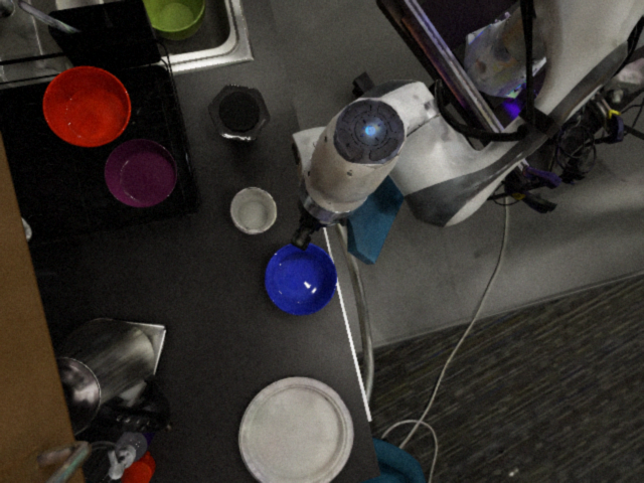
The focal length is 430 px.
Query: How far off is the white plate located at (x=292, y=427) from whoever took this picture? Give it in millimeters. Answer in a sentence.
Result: The scene depth at the white plate located at (x=292, y=427) is 858 mm.
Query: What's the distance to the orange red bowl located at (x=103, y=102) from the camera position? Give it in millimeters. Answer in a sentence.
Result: The orange red bowl located at (x=103, y=102) appears at a camera distance of 781 mm.
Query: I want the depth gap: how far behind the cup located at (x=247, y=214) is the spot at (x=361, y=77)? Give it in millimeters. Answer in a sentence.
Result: The additional distance from the camera to the spot at (x=361, y=77), beyond the cup located at (x=247, y=214), is 892 mm.
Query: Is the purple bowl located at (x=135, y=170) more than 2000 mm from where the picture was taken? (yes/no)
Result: No
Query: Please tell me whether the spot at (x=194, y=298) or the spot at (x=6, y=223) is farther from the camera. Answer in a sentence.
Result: Ranking the spot at (x=194, y=298) and the spot at (x=6, y=223) by depth, the farther comes out as the spot at (x=194, y=298).
